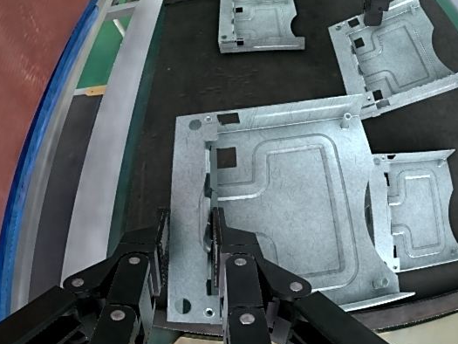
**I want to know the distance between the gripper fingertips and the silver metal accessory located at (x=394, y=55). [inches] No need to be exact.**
10

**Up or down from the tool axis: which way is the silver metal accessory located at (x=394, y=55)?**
up

